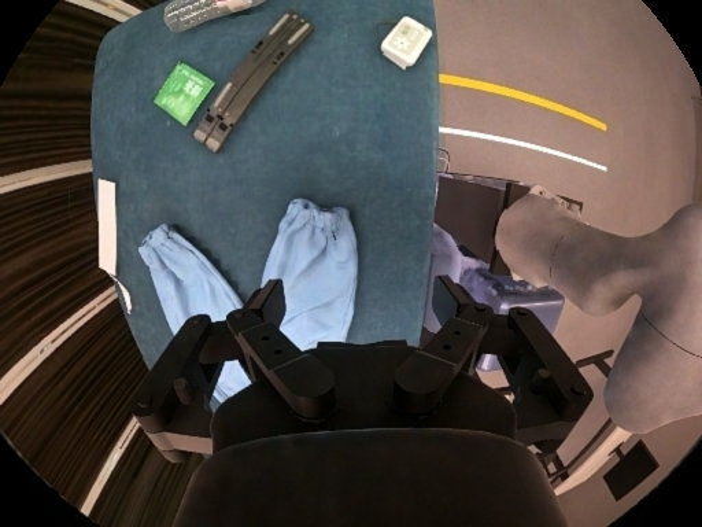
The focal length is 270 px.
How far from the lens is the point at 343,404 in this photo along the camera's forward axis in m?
0.062

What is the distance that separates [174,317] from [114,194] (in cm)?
28.6

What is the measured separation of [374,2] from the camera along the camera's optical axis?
0.291 meters

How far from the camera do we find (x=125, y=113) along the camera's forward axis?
33.4 cm

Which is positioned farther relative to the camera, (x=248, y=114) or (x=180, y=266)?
(x=180, y=266)

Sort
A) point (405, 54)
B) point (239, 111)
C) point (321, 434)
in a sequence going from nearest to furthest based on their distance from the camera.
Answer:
point (321, 434)
point (405, 54)
point (239, 111)

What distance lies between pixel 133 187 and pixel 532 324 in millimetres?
602

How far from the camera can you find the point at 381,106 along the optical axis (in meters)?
0.363

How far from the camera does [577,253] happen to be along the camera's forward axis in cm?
25.2

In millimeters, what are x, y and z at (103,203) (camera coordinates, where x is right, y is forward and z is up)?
(-523, 392, 126)

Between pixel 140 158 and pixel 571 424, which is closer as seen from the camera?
pixel 571 424

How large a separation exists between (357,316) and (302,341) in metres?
0.114

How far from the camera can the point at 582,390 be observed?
51 millimetres

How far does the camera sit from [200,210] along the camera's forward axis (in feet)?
1.360

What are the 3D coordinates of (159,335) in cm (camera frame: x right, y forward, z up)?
(-45.3, 51.3, -17.0)

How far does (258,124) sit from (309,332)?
1.202 feet

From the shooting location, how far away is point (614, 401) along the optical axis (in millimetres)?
159
